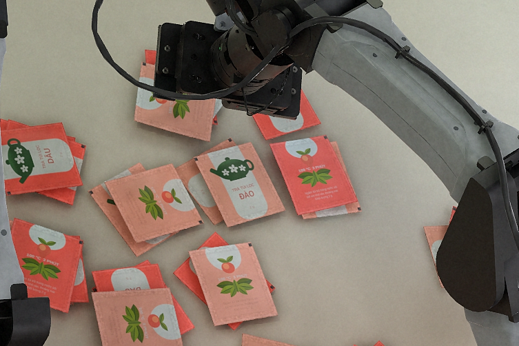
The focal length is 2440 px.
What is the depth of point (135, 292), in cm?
214.4
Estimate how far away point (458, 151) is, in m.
1.895
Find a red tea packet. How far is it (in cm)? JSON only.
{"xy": [307, 188], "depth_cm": 227.2}
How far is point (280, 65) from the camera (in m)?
2.032
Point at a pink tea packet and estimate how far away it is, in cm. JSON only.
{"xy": [238, 178], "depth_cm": 224.8}
